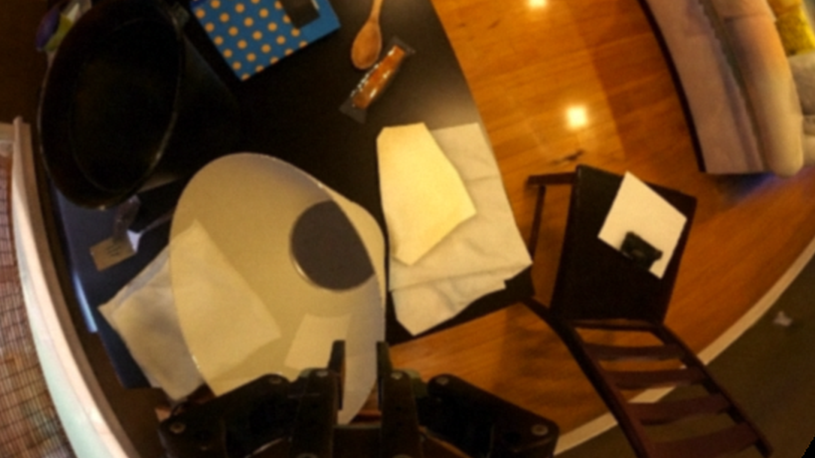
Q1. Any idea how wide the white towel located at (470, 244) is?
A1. 0.19 metres

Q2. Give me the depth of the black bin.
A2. 0.51 metres

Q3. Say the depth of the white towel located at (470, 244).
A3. 0.55 metres

